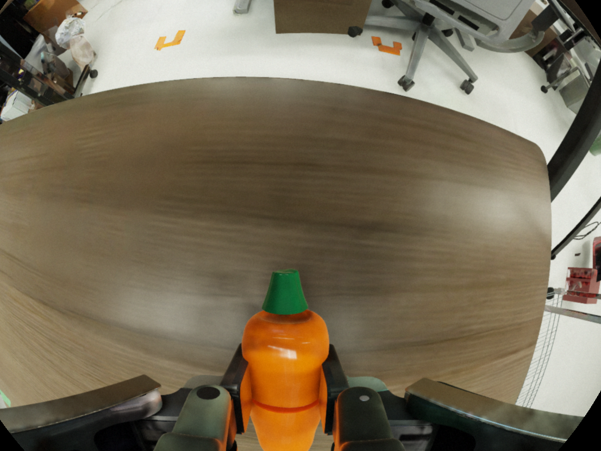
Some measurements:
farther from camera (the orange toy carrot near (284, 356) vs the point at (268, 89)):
The point at (268, 89).
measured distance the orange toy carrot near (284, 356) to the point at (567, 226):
1873 mm.
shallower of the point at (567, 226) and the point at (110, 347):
The point at (110, 347).
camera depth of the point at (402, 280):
122 mm.
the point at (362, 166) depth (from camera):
125 mm.
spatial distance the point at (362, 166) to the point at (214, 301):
105 mm.
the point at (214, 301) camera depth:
118 mm.
